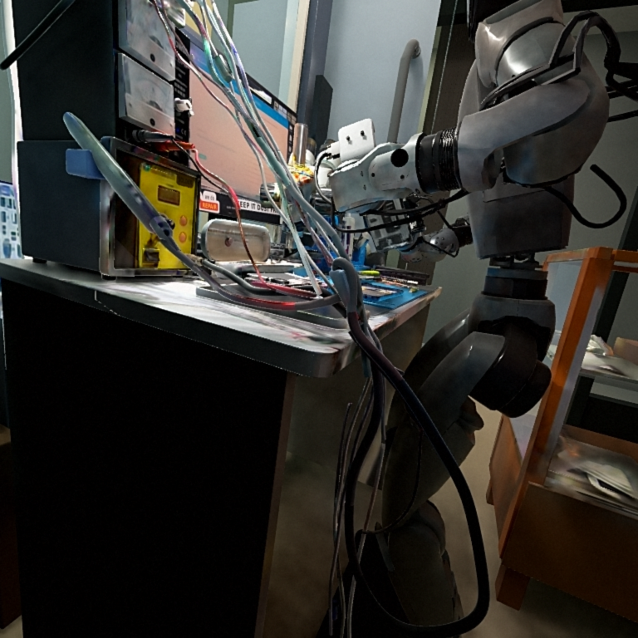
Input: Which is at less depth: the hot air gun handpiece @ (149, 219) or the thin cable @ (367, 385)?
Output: the thin cable
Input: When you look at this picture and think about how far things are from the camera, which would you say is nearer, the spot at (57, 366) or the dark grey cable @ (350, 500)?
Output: the dark grey cable @ (350, 500)
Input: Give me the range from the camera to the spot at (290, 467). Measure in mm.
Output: 1197 mm
